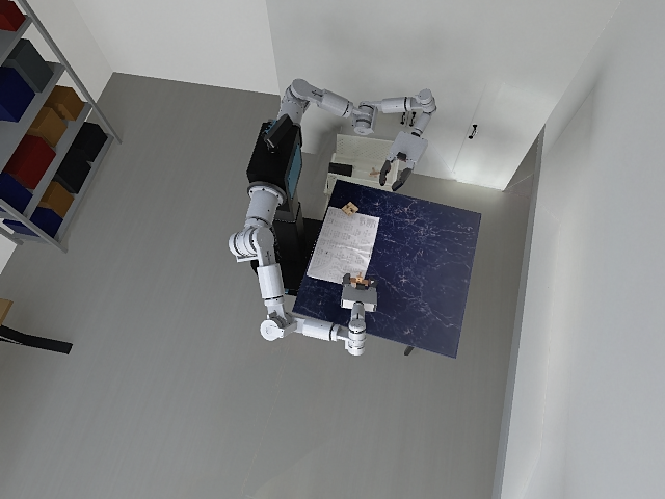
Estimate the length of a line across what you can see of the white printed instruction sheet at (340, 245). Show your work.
Physical size ~ 29.0 cm
Edge pixels: (318, 240), (371, 253)
Apparent size = sqrt((371 - 318)**2 + (253 - 240)**2) = 55 px
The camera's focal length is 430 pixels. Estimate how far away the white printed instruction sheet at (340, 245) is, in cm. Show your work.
Distance = focal length * physical size / apparent size = 430 * 29.0 / 55 = 226.7 cm
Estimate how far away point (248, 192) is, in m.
1.925
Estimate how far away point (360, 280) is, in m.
2.118
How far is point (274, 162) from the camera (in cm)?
187.5
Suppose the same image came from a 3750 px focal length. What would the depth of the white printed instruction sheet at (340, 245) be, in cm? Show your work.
Distance = focal length * physical size / apparent size = 3750 * 29.0 / 55 = 1977.3 cm
